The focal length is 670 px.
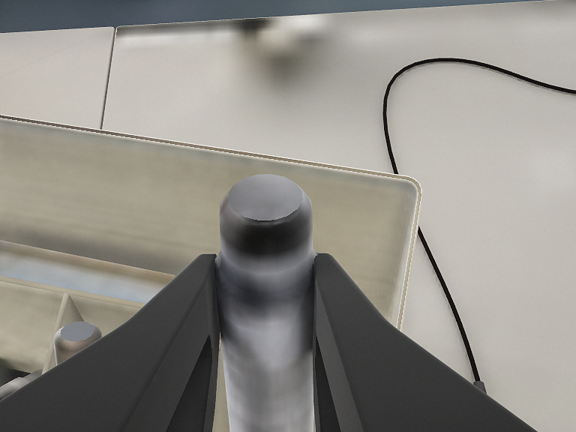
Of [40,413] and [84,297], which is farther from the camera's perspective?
[84,297]

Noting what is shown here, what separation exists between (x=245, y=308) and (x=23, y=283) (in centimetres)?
16.6

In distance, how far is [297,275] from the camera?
10.6 cm

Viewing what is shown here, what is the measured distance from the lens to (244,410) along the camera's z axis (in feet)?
0.41

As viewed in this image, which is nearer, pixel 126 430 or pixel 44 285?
pixel 126 430

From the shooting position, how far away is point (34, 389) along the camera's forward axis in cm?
6.6

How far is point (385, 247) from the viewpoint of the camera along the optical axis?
274 mm

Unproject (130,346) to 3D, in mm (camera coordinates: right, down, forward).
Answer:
(-18, 15, 77)

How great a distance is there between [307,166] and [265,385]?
0.14m

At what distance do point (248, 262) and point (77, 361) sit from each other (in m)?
0.04

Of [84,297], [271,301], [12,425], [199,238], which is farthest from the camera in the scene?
[199,238]

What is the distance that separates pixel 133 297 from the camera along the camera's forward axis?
0.980 ft

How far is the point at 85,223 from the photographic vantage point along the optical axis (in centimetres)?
31.2

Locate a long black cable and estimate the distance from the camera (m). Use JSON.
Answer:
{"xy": [388, 88], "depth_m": 0.437}

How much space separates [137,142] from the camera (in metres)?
0.26

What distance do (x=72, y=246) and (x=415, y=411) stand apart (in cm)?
29.5

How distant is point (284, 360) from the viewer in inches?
4.55

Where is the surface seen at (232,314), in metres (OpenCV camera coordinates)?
(-0.009, 0.016, 0.110)
